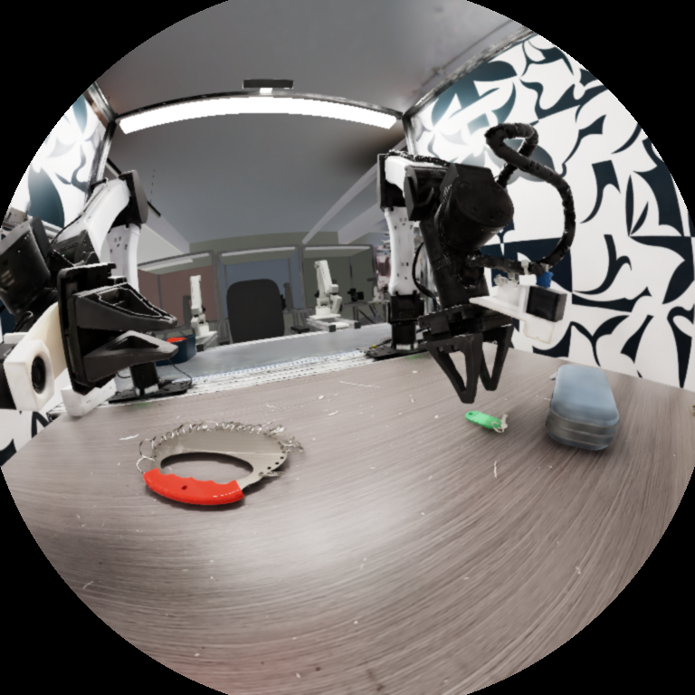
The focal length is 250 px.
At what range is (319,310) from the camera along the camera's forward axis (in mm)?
1318

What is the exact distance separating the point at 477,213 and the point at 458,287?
8.6cm

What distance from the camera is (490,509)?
13.9 cm

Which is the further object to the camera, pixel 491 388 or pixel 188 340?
pixel 188 340

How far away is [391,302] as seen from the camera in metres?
0.55

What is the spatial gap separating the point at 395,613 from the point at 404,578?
24 mm

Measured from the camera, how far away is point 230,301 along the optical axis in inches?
73.17

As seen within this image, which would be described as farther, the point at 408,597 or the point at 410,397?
the point at 410,397

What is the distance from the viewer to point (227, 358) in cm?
70.3

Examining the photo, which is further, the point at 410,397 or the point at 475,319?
the point at 410,397

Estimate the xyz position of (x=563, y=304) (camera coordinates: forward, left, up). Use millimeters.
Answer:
(160, -185, 37)

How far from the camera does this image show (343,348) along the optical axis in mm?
711

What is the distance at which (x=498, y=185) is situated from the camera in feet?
0.54

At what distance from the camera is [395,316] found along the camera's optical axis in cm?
56.7

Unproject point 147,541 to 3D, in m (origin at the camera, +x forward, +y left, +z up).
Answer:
(0.107, 0.152, -0.147)

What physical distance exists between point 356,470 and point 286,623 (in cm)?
15.0

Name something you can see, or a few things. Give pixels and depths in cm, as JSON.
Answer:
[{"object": "blue-grey container", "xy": [579, 388], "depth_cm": 20.6}, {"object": "green key tag", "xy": [495, 422], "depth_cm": 24.3}]

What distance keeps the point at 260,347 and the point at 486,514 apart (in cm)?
81.0
